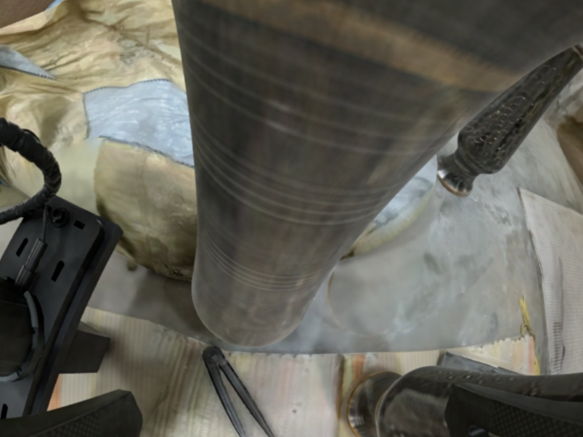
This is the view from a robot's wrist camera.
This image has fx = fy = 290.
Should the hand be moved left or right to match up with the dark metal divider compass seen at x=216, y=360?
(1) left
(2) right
(1)
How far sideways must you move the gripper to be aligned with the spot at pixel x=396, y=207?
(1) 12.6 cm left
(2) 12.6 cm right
(2)
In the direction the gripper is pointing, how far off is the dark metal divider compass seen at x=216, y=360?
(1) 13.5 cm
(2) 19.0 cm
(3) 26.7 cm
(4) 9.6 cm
(2)
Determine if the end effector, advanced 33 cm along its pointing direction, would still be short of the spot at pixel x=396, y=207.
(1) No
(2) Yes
(1)
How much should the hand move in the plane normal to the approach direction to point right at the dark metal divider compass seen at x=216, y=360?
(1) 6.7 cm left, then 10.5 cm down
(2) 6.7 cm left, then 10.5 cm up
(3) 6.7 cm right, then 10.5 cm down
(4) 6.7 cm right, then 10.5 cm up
(1)
